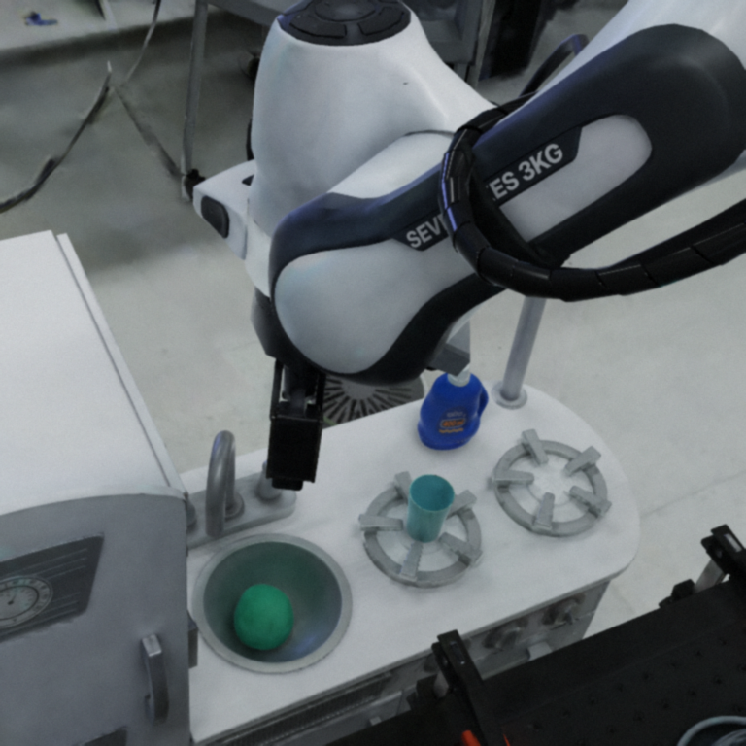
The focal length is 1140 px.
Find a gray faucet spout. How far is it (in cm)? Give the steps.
Location: (220, 459)
Edge pixels: (219, 537), (221, 431)
Apparent size = √((221 - 219)² + (537 - 431)²) = 106 px
Real size ≈ 10.3 cm
Distance = focal length · real size / apparent size = 1140 · 10.3 / 106 = 110.8 cm
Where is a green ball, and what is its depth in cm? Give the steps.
Location: (257, 604)
Edge pixels: (264, 584), (264, 649)
Apparent size = 649 - 584 = 65 px
Real size ≈ 6.7 cm
Distance = focal length · real size / apparent size = 1140 · 6.7 / 65 = 117.5 cm
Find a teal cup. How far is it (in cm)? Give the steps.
Location: (427, 502)
Edge pixels: (408, 499), (446, 516)
Apparent size = √((446 - 408)² + (516 - 499)²) = 42 px
Real size ≈ 4.6 cm
Distance = focal length · real size / apparent size = 1140 · 4.6 / 42 = 124.9 cm
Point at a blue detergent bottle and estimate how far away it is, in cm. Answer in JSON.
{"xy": [458, 423], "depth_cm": 130.6}
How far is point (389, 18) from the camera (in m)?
0.58
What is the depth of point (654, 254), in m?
0.36
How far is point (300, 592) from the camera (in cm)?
124.4
